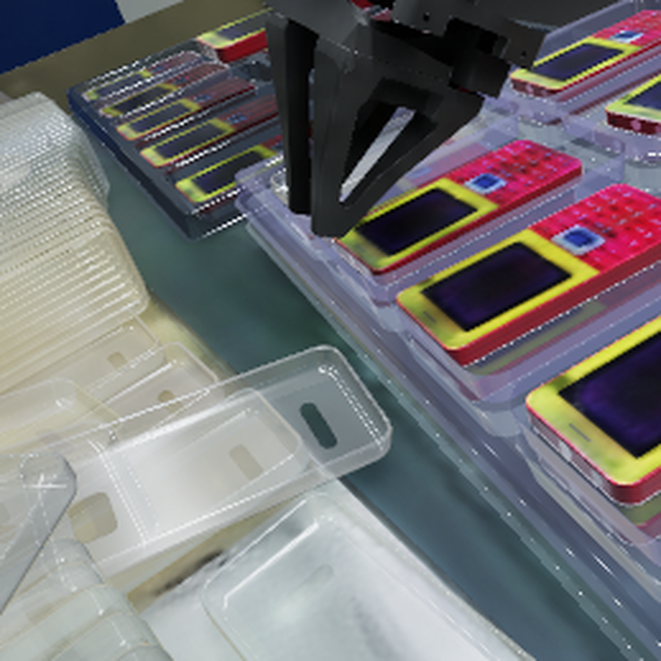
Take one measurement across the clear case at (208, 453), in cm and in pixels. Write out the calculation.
Real span ≈ 10.2 cm
Opposite edges: (109, 498), (364, 385)
Span in pixels = √((364 − 109)² + (498 − 385)²) = 279 px
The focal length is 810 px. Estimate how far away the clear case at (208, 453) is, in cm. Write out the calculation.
Distance = focal length × real span / span in pixels = 810 × 10.2 / 279 = 29.6 cm
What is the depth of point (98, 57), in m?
1.463
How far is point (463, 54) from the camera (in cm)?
29.0
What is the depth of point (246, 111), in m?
0.656
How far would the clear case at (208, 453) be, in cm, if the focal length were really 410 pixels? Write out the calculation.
Distance = focal length × real span / span in pixels = 410 × 10.2 / 279 = 15.0 cm
